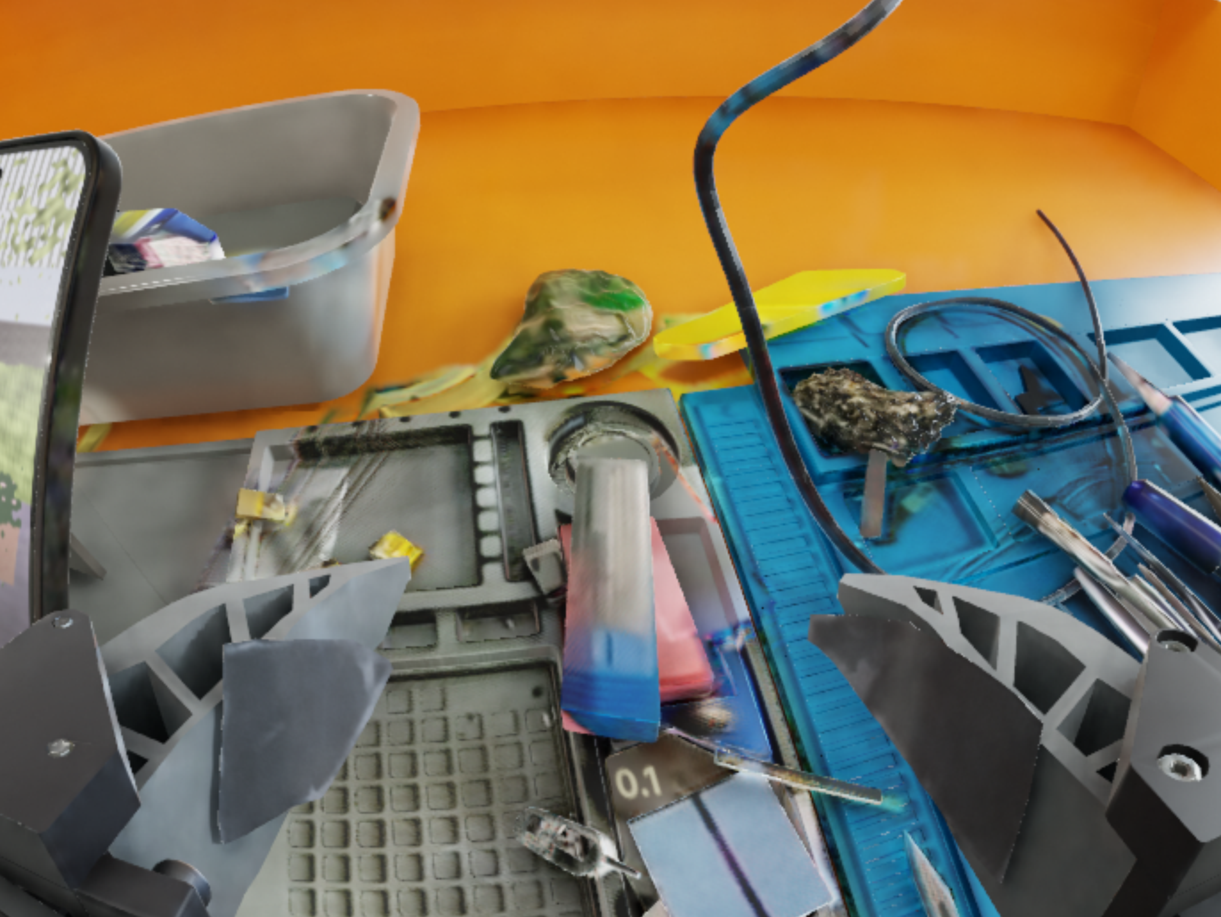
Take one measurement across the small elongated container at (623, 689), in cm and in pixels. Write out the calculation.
Real size: about 1.9 cm
Opposite edges: (567, 598), (654, 598)
Size in the image = 654 - 567 = 87 px
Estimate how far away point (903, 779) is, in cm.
12.9
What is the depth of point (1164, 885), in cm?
3.2
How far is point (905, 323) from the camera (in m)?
0.24
